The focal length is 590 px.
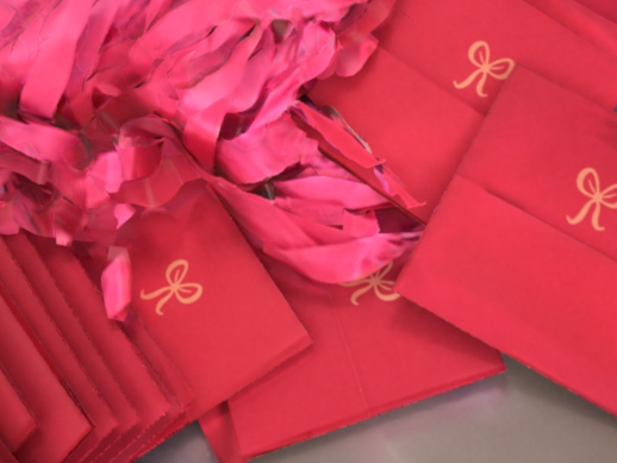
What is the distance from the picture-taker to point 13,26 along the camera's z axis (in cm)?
36.6

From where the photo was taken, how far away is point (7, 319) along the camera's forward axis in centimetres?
29.4

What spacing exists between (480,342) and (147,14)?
24.2 centimetres

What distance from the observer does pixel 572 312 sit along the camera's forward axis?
292 mm

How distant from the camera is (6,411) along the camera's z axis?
10.80 inches

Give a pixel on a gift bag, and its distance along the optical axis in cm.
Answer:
(220, 419), 30.9 cm

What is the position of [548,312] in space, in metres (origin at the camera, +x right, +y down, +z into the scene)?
(0.119, 0.040, 0.292)

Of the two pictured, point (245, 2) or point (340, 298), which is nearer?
point (245, 2)

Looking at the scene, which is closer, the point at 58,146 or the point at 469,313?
the point at 469,313

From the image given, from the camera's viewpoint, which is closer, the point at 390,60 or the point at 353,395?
the point at 353,395

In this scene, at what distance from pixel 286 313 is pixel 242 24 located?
14.9 centimetres

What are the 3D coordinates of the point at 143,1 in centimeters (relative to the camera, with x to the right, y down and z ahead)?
(-9.1, -12.7, 33.1)

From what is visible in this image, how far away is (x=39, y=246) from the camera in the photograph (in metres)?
0.337

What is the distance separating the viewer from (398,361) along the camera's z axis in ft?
0.998

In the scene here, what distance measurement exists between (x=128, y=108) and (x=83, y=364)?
134 millimetres

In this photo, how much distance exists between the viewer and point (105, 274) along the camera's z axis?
0.306 metres

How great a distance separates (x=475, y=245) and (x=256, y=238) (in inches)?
4.78

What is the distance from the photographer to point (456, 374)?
0.976 ft
